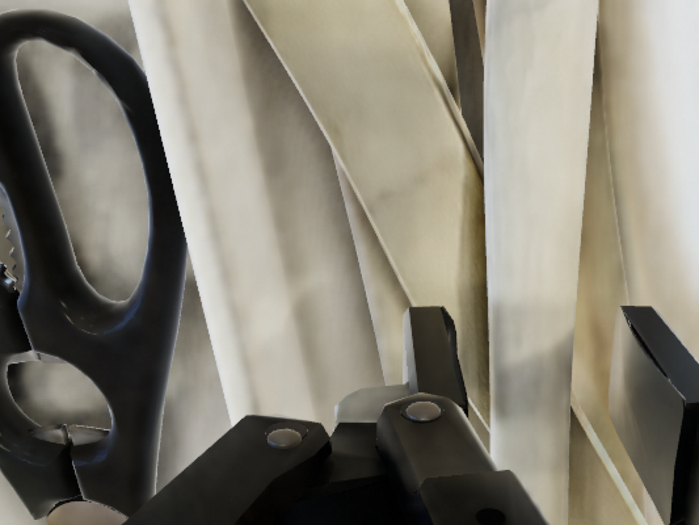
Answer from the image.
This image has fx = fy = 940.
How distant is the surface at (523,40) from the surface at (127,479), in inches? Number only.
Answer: 5
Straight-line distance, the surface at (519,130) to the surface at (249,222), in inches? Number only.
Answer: 2
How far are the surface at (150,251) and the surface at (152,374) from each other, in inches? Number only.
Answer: 1
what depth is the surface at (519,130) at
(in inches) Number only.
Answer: 7
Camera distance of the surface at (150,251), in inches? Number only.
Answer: 7
